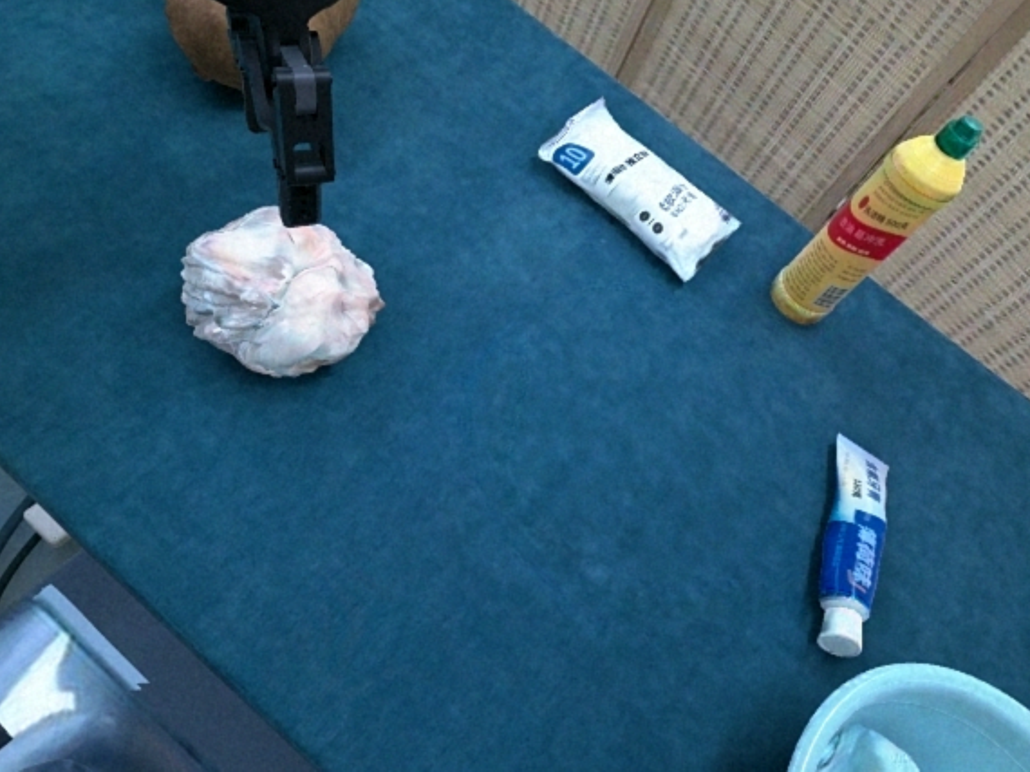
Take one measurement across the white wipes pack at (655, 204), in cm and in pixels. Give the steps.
Physical size ≈ 19.5 cm
Endpoints: (567, 123), (711, 256)
Size in pixels = √((711 − 567)² + (256 − 123)²) = 196 px
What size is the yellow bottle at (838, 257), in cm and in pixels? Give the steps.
Physical size ≈ 20.1 cm
Endpoints: (782, 314), (943, 153)
Size in pixels = √((943 − 782)² + (314 − 153)²) = 228 px
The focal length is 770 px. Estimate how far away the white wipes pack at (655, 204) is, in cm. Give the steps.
Distance = focal length × physical size / size in pixels = 770 × 19.5 / 196 = 76.6 cm
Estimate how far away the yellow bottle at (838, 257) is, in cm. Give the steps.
Distance = focal length × physical size / size in pixels = 770 × 20.1 / 228 = 67.9 cm
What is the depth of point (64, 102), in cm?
61.9
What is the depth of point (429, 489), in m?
0.545
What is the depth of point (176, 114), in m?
0.649
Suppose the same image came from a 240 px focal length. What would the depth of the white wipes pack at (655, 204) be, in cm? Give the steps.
Distance = focal length × physical size / size in pixels = 240 × 19.5 / 196 = 23.9 cm
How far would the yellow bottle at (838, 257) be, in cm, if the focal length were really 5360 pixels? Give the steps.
Distance = focal length × physical size / size in pixels = 5360 × 20.1 / 228 = 472.5 cm
